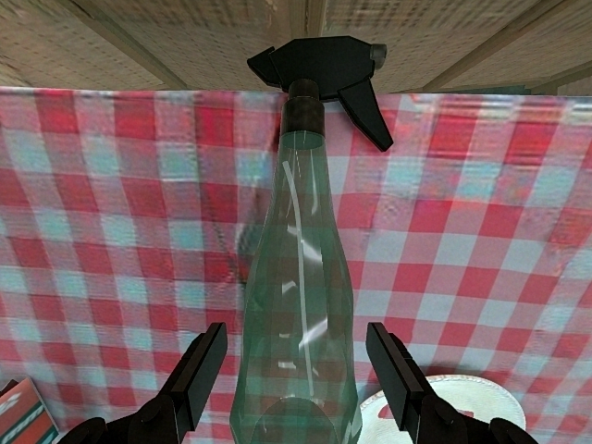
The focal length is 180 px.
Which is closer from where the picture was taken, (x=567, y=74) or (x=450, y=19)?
(x=450, y=19)

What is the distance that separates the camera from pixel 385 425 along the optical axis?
22.1cm

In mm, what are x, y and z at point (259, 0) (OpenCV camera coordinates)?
(-61, -372, 294)

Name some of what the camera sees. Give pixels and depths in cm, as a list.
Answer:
- green spray bottle (313,271): 9.9 cm

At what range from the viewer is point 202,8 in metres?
0.34

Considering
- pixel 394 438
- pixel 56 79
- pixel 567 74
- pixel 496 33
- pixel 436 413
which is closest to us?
pixel 436 413

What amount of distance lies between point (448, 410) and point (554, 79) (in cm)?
128.5

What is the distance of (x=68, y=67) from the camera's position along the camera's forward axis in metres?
0.55

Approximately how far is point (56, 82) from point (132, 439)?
107.2cm

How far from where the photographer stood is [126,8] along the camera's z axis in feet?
1.25

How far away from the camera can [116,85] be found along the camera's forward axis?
659 mm

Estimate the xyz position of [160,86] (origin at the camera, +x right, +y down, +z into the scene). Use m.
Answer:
(-0.540, -0.540, 0.699)

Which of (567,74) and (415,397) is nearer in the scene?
(415,397)

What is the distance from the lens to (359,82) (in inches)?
4.54

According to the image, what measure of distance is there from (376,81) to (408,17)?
0.833 ft

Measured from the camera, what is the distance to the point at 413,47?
0.44m

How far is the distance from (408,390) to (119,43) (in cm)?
88.3

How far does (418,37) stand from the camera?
0.41 meters
